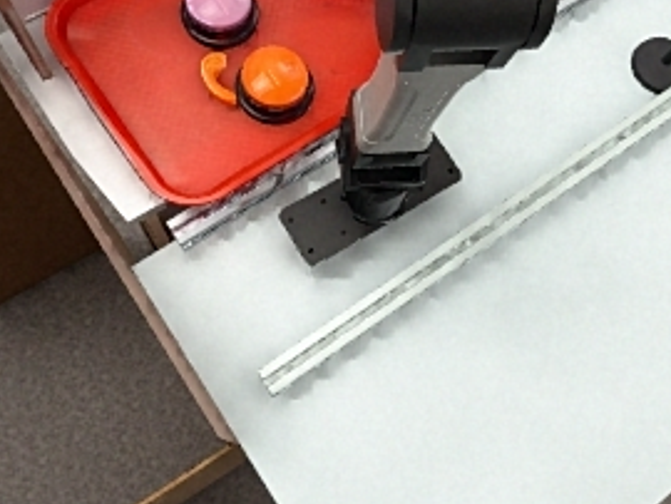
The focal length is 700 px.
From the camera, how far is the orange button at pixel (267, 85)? 29.3 inches
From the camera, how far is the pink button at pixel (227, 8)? 30.3 inches
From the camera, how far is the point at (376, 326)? 29.6 inches
